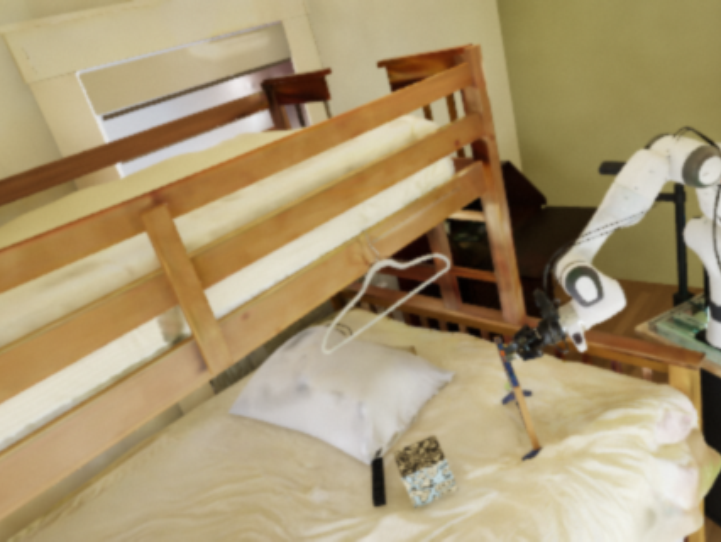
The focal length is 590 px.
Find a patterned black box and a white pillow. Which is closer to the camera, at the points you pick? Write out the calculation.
Patterned black box: at (423, 486), depth ≈ 156.4 cm
White pillow: at (354, 415), depth ≈ 179.9 cm
Comparison: 156.4 < 179.9
Closer: patterned black box
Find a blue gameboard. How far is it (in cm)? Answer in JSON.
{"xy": [513, 383], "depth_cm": 157.5}
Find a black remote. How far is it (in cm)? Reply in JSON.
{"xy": [378, 461], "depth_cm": 174.4}
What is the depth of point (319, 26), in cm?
264.8
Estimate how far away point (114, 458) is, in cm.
219.3
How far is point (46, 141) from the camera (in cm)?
191.0
